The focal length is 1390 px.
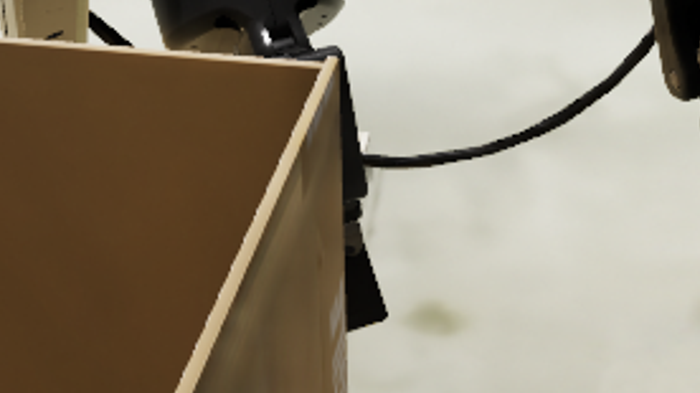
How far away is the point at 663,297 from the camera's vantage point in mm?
834

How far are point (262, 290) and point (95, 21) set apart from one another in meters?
0.373

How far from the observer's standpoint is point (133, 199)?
0.357 m

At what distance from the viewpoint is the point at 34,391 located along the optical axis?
1.296 ft

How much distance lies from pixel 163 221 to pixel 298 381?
0.245 ft

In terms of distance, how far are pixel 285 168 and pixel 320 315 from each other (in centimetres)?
5.6

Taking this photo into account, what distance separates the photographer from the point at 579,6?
1202 mm

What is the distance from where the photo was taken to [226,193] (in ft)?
1.151

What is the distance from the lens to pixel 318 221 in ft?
1.021

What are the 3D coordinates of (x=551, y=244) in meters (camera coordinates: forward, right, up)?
(0.887, 0.130, -0.031)

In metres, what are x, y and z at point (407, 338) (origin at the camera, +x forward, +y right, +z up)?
(0.807, 0.033, -0.083)

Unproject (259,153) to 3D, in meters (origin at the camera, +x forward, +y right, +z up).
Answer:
(0.343, -0.022, 0.010)

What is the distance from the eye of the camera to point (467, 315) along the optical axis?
0.824m

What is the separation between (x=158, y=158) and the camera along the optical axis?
0.350 m

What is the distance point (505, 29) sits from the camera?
1.165 metres

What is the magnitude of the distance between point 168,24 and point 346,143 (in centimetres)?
9.3
